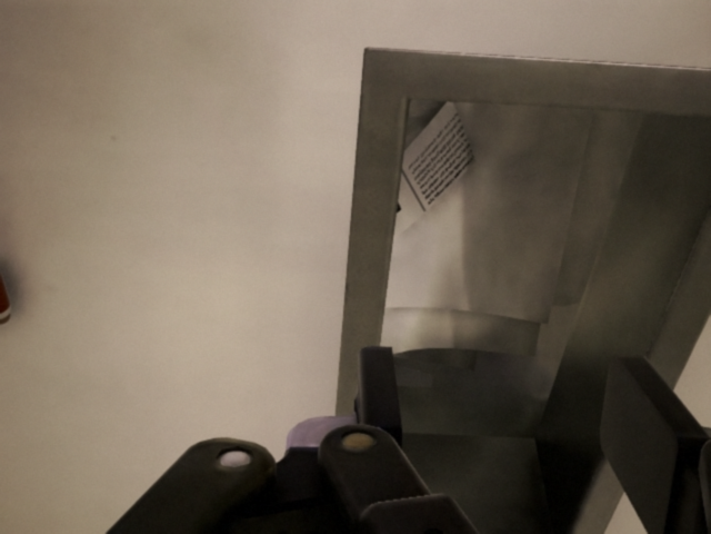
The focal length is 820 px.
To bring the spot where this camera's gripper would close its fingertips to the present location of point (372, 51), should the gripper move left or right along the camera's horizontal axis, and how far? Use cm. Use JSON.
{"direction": "left", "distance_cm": 2.4}

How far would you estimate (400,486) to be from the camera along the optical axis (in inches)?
4.44

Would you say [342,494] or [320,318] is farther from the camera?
[320,318]

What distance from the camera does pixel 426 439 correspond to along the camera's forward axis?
566 mm

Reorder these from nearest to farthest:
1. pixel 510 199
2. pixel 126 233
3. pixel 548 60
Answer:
pixel 548 60 → pixel 126 233 → pixel 510 199

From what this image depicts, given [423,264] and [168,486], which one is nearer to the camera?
[168,486]

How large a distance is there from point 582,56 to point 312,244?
0.425 feet

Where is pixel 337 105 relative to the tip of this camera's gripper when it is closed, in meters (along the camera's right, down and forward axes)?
(-0.036, -0.085, 0.125)

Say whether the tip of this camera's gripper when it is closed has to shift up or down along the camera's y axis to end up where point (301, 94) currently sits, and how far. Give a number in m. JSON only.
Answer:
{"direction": "up", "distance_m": 0.088}

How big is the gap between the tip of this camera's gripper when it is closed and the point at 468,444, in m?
0.406

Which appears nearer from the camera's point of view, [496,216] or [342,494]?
[342,494]

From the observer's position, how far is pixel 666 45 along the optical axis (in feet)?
0.931

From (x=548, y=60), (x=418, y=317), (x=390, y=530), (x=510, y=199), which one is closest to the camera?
(x=390, y=530)

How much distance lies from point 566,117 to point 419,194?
0.098 m

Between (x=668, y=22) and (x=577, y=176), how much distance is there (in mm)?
231

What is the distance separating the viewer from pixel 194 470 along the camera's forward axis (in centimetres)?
11.5

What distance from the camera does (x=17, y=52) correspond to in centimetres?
28.6

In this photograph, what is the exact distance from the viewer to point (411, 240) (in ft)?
1.764

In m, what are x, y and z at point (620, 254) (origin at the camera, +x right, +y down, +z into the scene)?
(0.139, -0.007, 0.427)

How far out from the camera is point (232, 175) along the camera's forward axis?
12.57 inches

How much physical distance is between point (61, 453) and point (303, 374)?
0.479ft

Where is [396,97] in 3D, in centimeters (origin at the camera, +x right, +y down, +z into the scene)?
(1.5, -6.1, 29.6)

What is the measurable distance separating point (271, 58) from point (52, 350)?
18.7 centimetres

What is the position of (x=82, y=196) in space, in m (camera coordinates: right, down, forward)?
(-0.109, -0.028, 0.326)

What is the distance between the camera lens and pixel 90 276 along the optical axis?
0.354m

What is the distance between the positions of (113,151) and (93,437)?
18.1cm

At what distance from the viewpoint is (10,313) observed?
368mm
